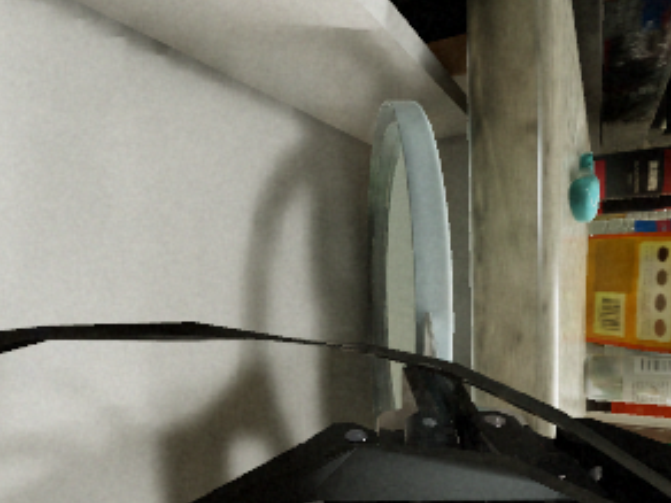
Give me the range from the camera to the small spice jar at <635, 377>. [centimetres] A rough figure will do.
About 42 cm
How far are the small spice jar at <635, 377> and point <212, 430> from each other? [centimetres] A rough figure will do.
About 37 cm
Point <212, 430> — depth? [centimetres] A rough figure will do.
About 21 cm
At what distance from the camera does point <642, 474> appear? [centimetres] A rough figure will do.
About 7 cm
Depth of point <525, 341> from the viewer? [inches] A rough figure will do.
About 8 in
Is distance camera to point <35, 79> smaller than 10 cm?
No
